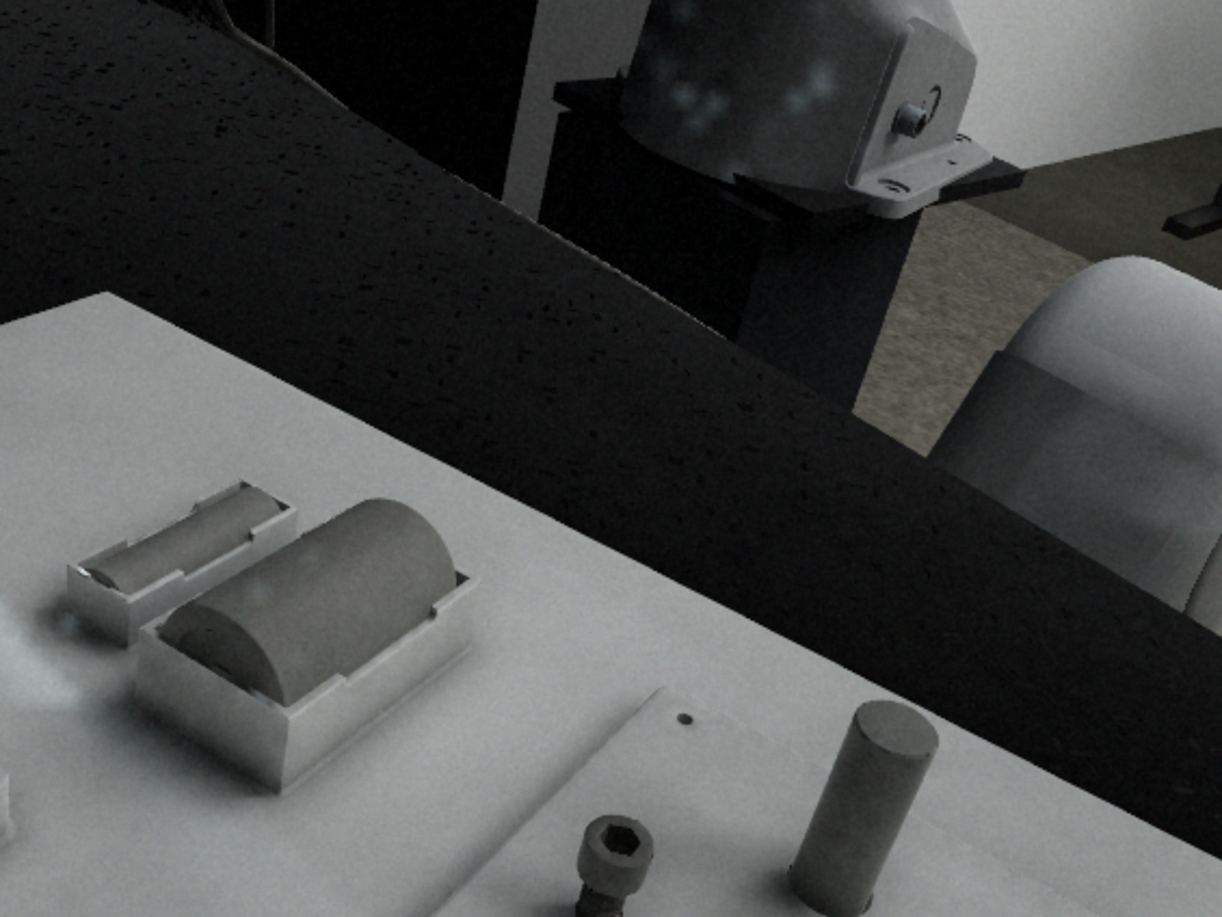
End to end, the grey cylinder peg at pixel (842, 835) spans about 0.05 m.
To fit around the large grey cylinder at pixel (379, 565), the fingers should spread 0.03 m.
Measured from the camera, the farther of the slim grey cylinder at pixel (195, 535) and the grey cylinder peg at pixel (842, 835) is the slim grey cylinder.
